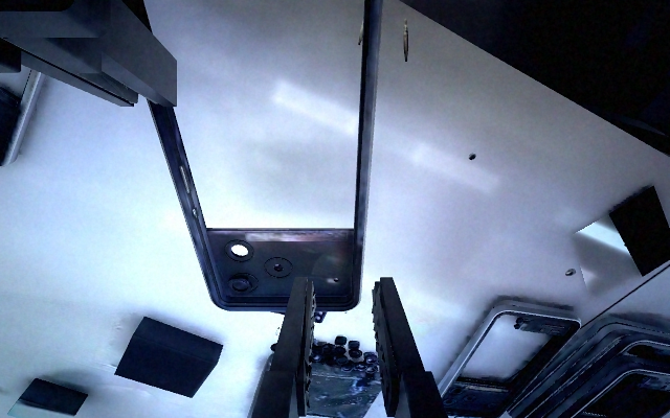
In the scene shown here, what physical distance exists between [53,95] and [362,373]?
344mm

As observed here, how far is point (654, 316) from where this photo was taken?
0.964ft

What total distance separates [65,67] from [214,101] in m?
0.132

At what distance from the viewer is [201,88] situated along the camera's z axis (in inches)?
7.47

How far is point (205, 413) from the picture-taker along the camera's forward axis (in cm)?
39.5

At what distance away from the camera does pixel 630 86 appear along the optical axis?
0.897 meters

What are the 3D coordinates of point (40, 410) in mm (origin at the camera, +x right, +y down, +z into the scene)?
(-319, 218, 347)

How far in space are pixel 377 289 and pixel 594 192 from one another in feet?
0.677

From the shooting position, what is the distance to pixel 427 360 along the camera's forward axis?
1.092 ft

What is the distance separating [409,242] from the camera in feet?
0.822

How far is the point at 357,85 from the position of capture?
0.617 feet

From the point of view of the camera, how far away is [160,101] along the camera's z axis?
0.344ft

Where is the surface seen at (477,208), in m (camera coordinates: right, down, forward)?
(0.104, 0.000, 0.233)

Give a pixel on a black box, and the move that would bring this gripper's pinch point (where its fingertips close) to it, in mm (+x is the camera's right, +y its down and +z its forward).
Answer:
[161,354], offset (-163, 103, 178)

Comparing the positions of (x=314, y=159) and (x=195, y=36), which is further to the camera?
(x=314, y=159)

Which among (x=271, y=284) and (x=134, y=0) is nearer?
(x=134, y=0)

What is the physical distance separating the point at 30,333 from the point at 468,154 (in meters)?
0.429

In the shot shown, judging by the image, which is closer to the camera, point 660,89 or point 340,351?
point 340,351
